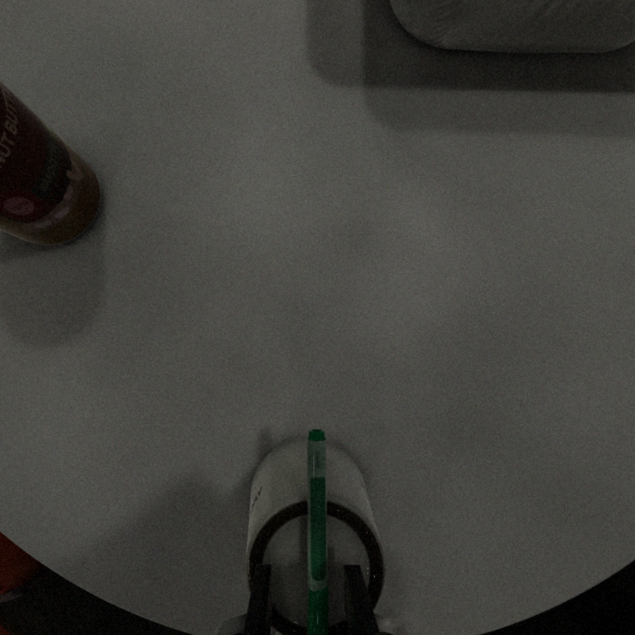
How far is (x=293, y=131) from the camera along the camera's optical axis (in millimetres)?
283

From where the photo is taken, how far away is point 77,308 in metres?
0.246

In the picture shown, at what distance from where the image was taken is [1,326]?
9.39 inches

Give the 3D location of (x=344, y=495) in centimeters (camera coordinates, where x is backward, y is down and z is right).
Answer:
(-17.1, 10.4, 1.5)

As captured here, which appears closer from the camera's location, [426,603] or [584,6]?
[426,603]

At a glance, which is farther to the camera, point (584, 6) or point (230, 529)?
point (584, 6)

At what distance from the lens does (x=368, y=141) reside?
28.7 centimetres

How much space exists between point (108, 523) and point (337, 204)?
333 millimetres

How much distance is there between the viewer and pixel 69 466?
22.9 centimetres

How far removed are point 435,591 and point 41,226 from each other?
42.5 centimetres

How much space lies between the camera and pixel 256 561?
0.497ft

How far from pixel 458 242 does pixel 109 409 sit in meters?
0.336

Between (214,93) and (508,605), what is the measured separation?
1.662ft

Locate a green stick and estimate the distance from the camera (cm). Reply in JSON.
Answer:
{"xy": [313, 565], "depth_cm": 14.4}

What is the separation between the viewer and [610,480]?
10.43 inches

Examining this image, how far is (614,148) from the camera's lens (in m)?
0.305

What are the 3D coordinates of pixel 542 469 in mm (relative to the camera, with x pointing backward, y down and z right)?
(-261, 129, 187)

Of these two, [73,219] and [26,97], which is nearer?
[73,219]
